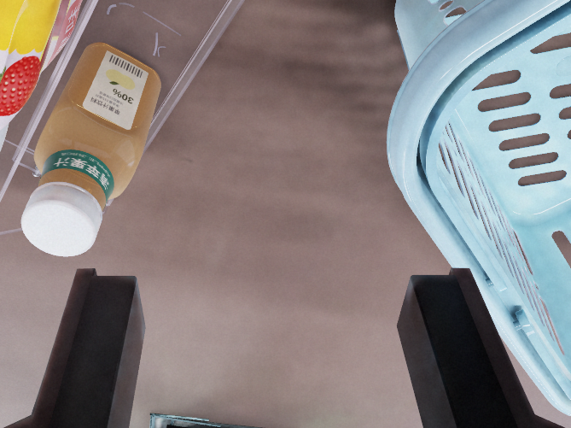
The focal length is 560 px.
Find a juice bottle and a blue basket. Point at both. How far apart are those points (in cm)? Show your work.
Juice bottle: pixel (80, 146), depth ≈ 31.2 cm
Blue basket: pixel (511, 20), depth ≈ 20.2 cm
Difference in the image plane ≈ 19.1 cm
Depth difference = 31.2 - 20.2 = 11.0 cm
Total distance = √(difference in the image plane² + depth difference²) = √(19.1² + 11.0²) = 22.0 cm
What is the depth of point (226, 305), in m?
0.578
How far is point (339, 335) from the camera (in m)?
0.610
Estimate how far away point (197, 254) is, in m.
0.531
